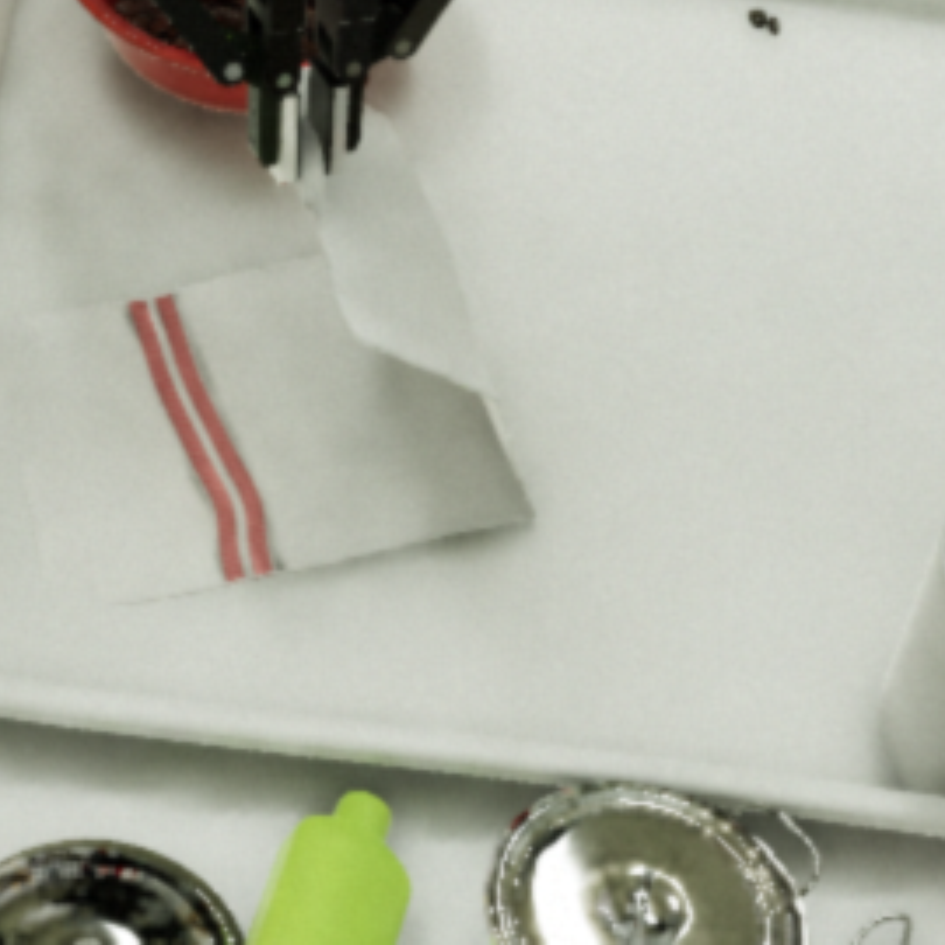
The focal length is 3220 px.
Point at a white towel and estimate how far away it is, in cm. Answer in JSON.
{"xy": [320, 453], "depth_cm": 117.8}
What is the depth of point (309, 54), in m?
1.30
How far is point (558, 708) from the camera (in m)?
1.11
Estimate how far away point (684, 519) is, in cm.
117.6
